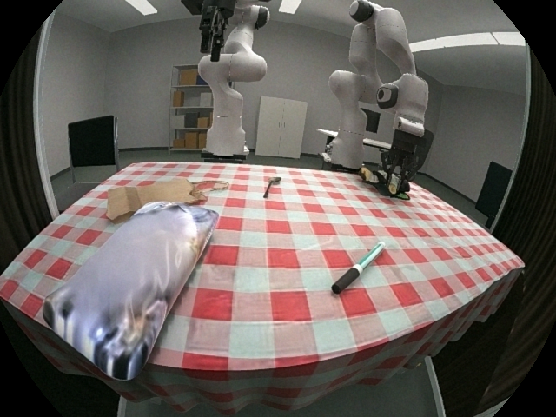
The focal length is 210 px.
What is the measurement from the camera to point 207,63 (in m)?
0.567

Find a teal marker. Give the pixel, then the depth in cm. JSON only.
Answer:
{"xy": [368, 258], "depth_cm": 26.6}

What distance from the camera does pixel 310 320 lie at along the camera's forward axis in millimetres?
189

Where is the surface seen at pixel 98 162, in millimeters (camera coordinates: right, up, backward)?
(-1149, 298, -946)

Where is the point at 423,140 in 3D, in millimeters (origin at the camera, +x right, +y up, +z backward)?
(368, 172, -412)

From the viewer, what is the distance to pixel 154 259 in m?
0.166

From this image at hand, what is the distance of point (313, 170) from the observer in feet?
2.304

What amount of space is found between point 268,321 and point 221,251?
0.402 feet

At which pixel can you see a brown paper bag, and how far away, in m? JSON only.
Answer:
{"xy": [127, 204], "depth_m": 0.315}

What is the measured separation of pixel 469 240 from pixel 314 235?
0.447 meters

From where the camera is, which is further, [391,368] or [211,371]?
[391,368]

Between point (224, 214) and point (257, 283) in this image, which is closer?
point (257, 283)

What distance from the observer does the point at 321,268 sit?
10.35 inches

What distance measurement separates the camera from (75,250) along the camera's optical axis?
0.658 feet

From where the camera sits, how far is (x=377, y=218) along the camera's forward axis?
1.382ft

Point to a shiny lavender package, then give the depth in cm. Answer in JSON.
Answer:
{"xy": [142, 291], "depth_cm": 13.3}

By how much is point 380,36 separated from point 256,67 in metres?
0.435

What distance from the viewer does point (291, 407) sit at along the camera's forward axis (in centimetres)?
20.3

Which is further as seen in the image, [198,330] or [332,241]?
[332,241]

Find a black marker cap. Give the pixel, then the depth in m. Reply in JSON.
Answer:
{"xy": [336, 287], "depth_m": 0.222}

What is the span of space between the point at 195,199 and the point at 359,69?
786 mm
